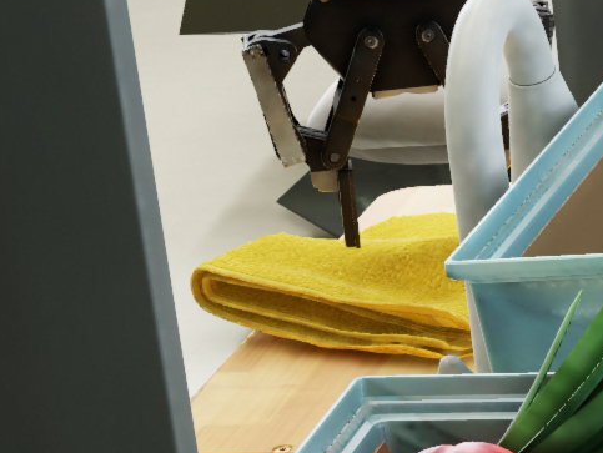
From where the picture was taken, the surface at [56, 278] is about 0.66 m away.
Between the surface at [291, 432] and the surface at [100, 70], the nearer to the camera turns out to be the surface at [100, 70].
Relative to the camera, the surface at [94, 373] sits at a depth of 0.67 m.
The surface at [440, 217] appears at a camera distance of 1.69 m.
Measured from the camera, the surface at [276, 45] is 1.54 m away.
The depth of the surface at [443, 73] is 1.54 m.
